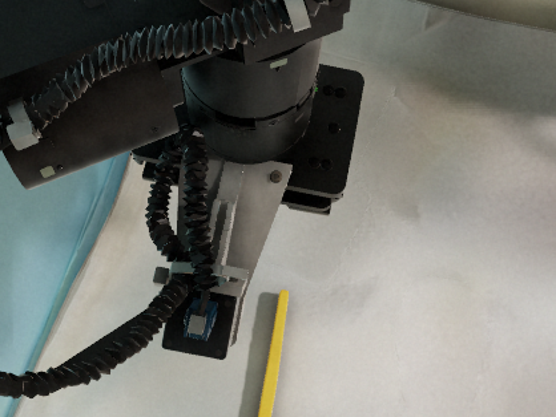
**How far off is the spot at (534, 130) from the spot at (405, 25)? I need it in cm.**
13.4

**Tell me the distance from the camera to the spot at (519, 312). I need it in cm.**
57.1

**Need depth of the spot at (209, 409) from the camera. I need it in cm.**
55.5

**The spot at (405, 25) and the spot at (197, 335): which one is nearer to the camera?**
spot at (197, 335)

